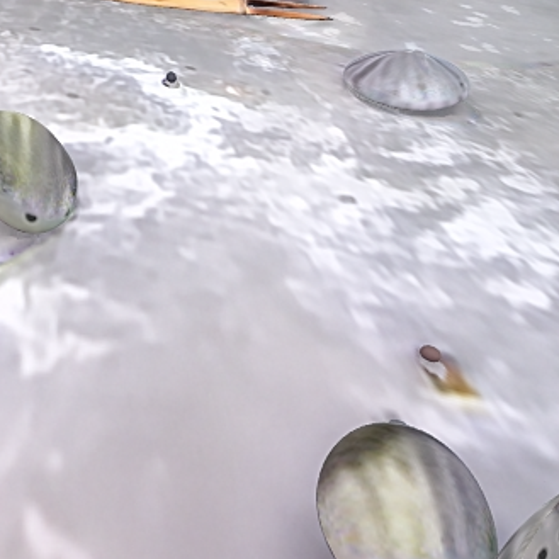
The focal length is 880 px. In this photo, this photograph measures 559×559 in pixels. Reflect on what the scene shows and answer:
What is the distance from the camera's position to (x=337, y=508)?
440mm

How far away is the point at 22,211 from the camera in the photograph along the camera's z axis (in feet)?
2.087

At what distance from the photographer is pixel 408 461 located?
0.470m

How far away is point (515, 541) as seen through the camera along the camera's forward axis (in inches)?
16.55

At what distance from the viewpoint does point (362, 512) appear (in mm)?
441

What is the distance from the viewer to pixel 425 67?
99.6cm

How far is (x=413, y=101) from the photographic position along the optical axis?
0.984m

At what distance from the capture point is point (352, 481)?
45.0 centimetres
